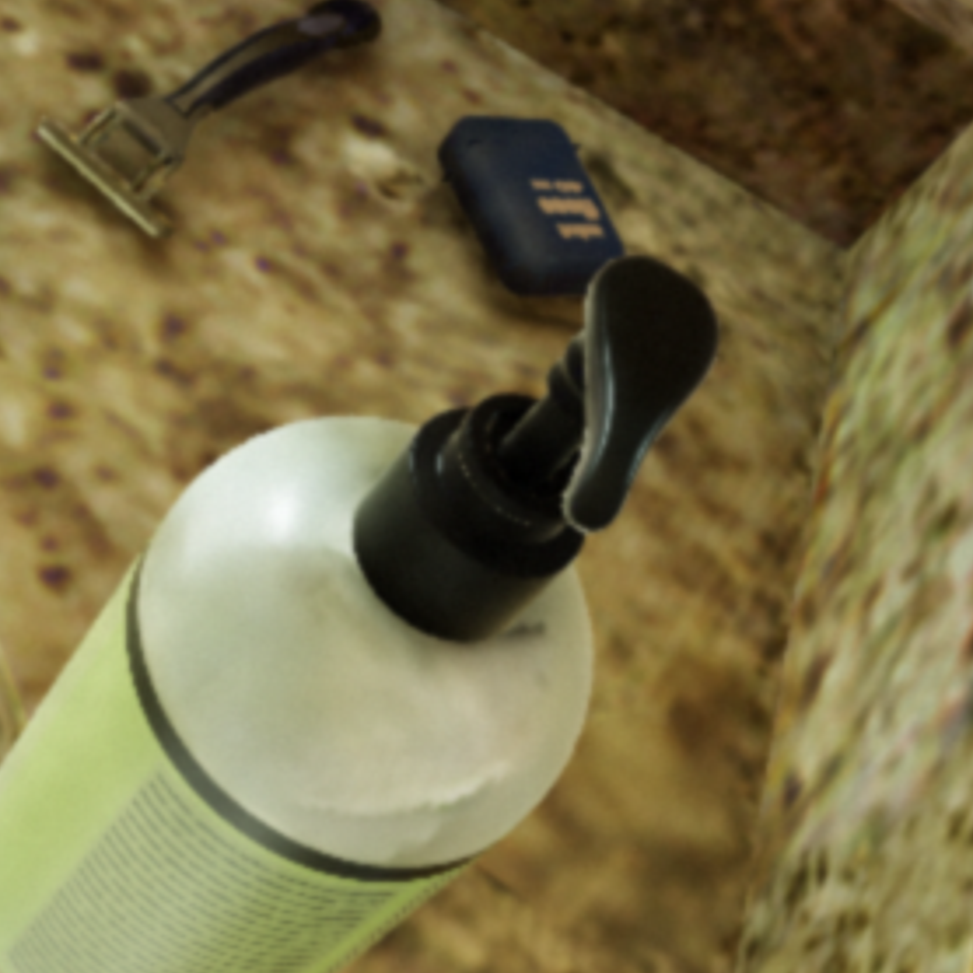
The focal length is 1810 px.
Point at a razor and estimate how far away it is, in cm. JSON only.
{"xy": [173, 110], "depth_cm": 43.4}
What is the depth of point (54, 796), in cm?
27.3
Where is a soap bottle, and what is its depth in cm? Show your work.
Pixel: (169, 887)
Opposite edges: (94, 619), (417, 906)
Span in pixels = sqrt((417 - 94)^2 + (906 - 619)^2) = 432 px
Actual span: about 6.2 cm
Depth = focal length * actual span / span in pixels = 1810 * 6.2 / 432 = 26.0 cm
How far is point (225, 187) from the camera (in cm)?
45.5
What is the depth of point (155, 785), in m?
0.247
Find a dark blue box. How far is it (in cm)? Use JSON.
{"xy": [544, 246], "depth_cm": 46.8}
